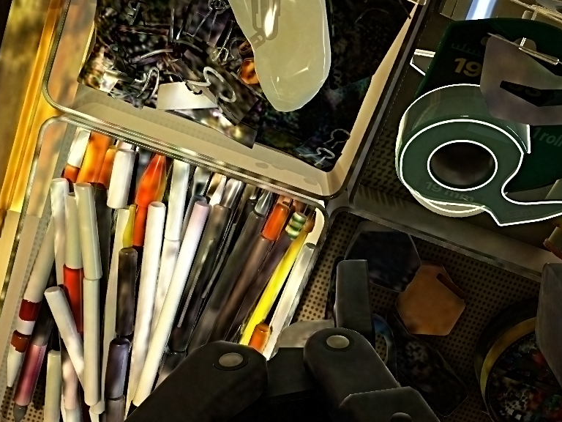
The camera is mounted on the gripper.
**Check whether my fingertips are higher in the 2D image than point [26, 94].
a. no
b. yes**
a

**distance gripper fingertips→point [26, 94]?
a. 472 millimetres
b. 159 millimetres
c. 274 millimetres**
c

